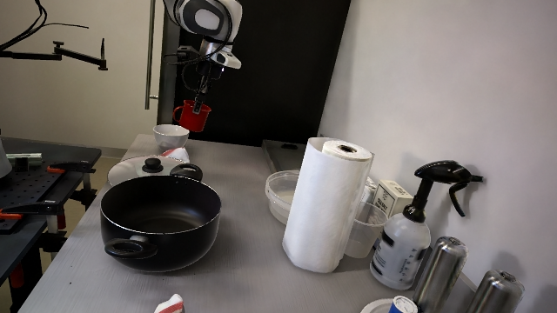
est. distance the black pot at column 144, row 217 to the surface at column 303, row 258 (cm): 40.0
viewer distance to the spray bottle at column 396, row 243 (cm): 67.9
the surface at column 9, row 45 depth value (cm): 62.2
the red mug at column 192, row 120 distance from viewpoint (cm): 101.6
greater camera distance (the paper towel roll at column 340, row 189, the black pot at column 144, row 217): black pot
